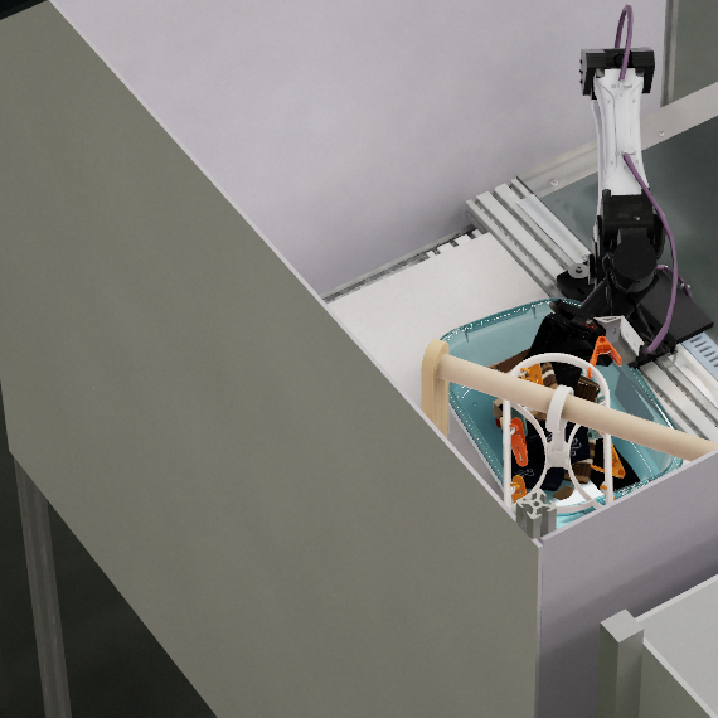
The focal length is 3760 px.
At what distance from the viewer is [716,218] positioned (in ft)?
17.56

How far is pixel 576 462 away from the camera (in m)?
5.00

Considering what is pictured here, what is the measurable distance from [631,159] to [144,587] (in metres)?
0.85

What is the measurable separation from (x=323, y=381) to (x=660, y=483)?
1.454 ft

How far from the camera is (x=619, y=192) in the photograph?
4930mm

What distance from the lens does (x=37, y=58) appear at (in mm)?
4414

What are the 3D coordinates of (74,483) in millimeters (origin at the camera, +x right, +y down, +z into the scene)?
(-375, 164, 4977)

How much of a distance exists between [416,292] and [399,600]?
1.22 meters

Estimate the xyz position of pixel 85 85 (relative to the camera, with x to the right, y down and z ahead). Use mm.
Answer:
(-314, -314, 4307)

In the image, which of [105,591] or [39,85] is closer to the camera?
[39,85]

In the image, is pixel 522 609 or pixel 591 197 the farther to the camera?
pixel 591 197

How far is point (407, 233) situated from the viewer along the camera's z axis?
17.598ft

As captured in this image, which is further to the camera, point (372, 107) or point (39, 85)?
point (372, 107)

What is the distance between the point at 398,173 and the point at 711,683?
160.0cm

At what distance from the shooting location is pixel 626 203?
4.92 metres

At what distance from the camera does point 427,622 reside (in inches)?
159.88

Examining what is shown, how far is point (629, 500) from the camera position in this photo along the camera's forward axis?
12.334 ft
